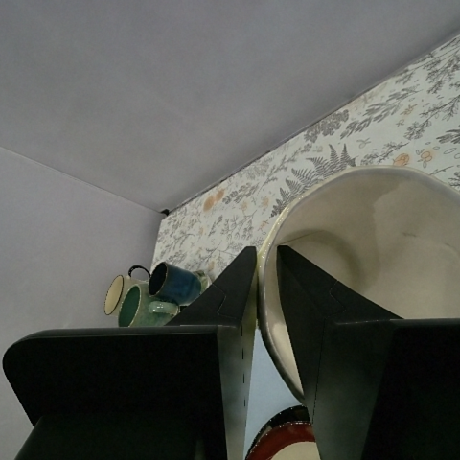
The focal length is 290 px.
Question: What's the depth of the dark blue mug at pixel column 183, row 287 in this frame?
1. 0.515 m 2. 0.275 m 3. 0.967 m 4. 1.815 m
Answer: 1. 0.515 m

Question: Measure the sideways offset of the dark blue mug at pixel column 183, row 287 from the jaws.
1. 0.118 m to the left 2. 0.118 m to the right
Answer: 1. 0.118 m to the left

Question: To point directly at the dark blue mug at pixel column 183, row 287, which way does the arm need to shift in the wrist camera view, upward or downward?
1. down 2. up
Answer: 1. down

